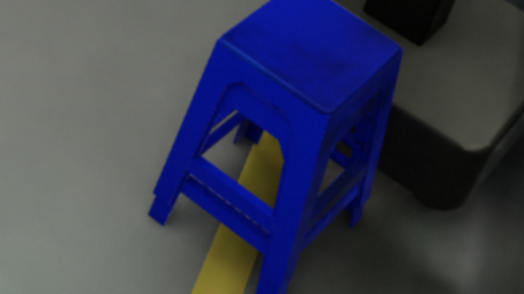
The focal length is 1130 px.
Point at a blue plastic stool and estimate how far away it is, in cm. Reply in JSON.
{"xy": [285, 74], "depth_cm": 223.7}
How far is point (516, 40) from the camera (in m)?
2.927
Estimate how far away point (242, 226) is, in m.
2.478
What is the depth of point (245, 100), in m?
2.309
